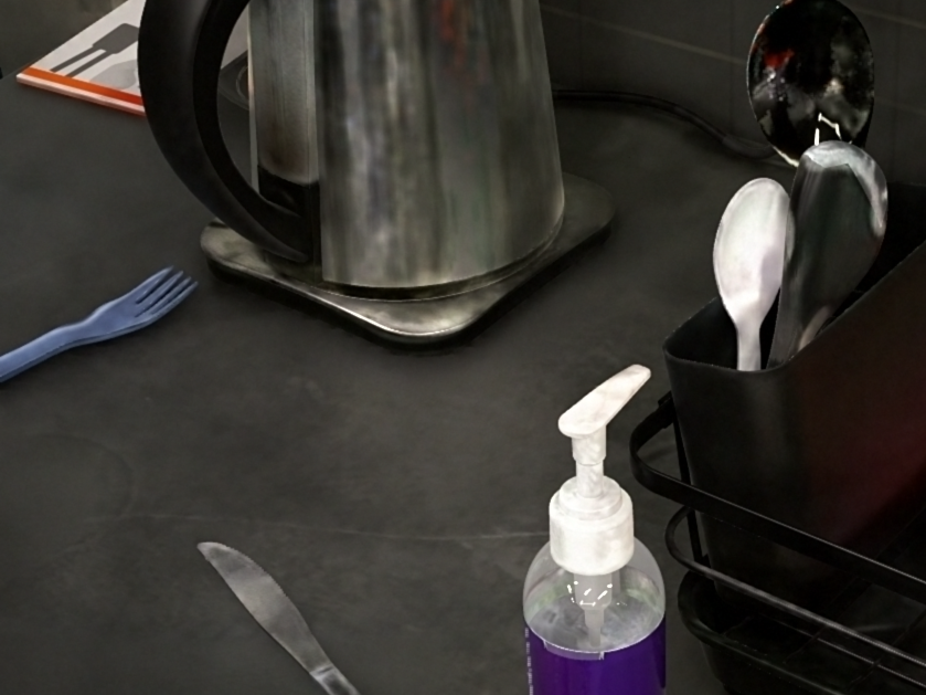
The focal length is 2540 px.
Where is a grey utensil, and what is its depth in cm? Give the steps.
Pixel: (818, 248)
Edge pixels: (783, 252), (871, 264)
Apparent span = sqrt((871 - 783)**2 + (264 - 252)**2) = 89 px
Physical span ~ 3.5 cm
Depth = focal length * physical span / apparent span = 2540 * 3.5 / 89 = 99.9 cm
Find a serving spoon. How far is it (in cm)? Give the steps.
Pixel: (817, 77)
Edge pixels: (748, 95), (872, 61)
Apparent span = sqrt((872 - 748)**2 + (95 - 61)**2) = 129 px
Physical span ~ 5.0 cm
Depth = focal length * physical span / apparent span = 2540 * 5.0 / 129 = 98.4 cm
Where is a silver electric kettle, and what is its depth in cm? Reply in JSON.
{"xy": [381, 192], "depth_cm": 118.3}
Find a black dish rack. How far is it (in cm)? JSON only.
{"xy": [781, 529], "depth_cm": 89.0}
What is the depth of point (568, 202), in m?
1.28
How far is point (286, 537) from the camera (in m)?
1.10
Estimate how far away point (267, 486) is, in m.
1.13
